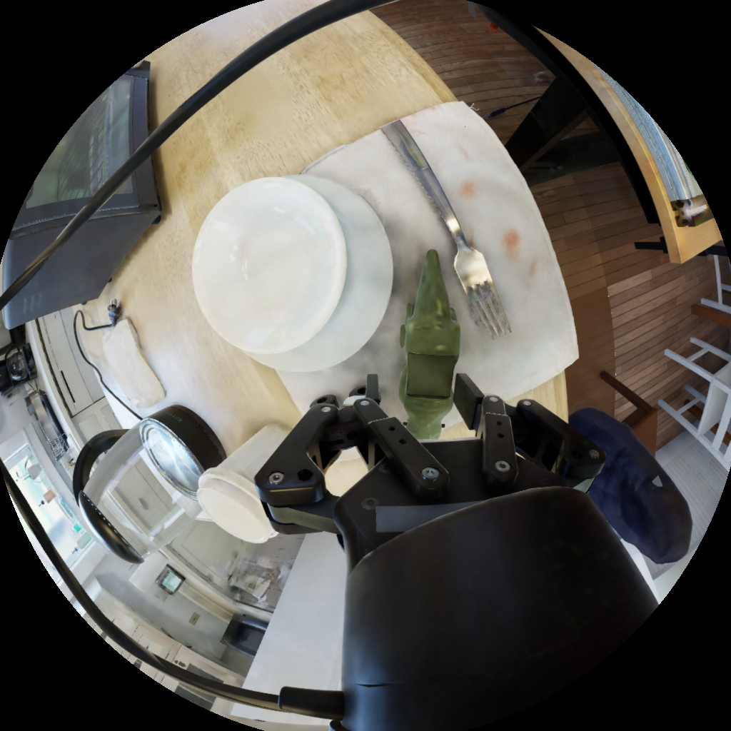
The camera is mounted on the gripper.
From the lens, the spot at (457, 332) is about 16.3 cm away.
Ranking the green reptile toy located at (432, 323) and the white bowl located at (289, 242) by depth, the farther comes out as the white bowl.
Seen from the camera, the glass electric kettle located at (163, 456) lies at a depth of 22.8 cm.
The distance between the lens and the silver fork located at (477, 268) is 18.6 cm.
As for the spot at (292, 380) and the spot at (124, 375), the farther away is the spot at (124, 375).
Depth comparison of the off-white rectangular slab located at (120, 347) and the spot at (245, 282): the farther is the off-white rectangular slab located at (120, 347).
